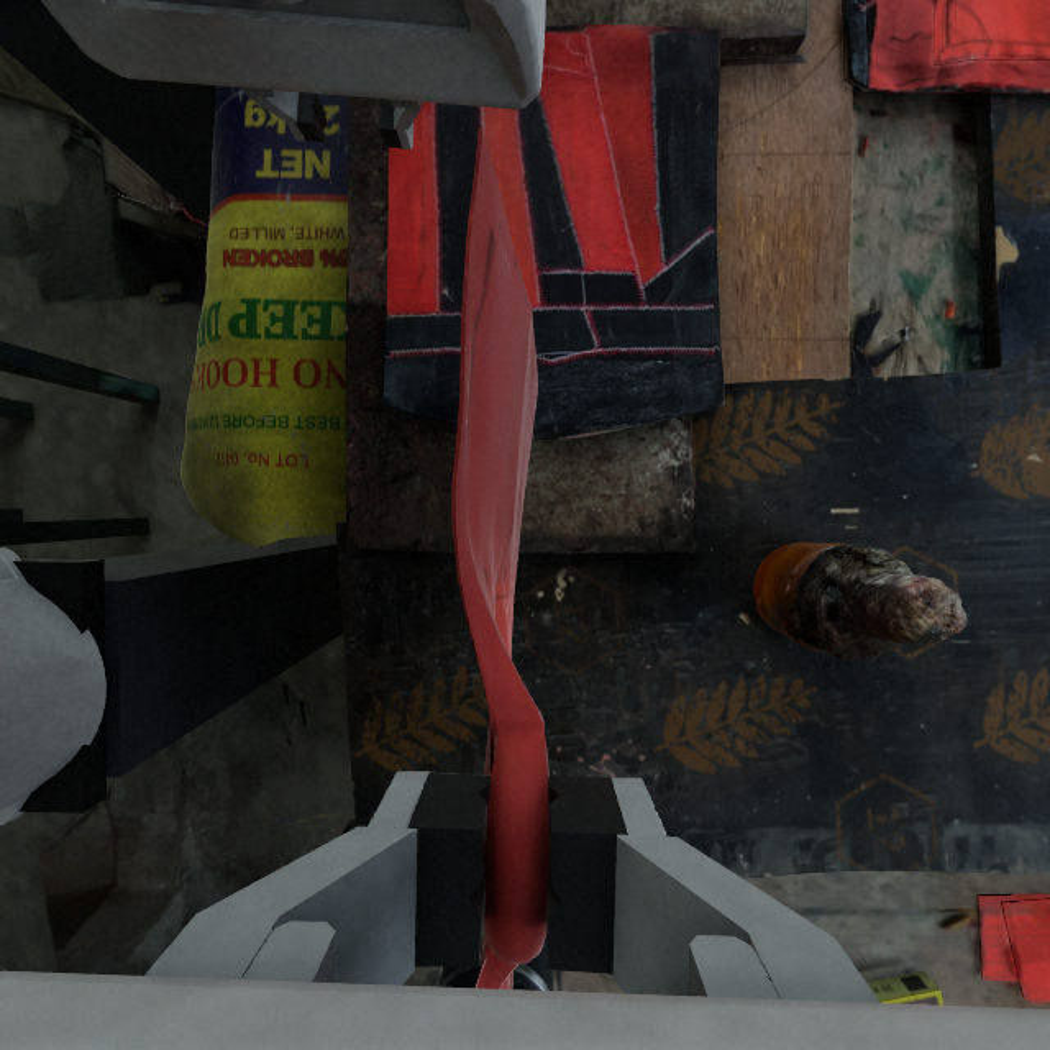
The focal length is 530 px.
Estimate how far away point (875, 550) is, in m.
0.277
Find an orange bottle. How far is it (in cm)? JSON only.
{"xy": [817, 602], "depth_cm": 27.3}
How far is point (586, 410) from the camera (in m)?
0.321
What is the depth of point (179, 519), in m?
1.133
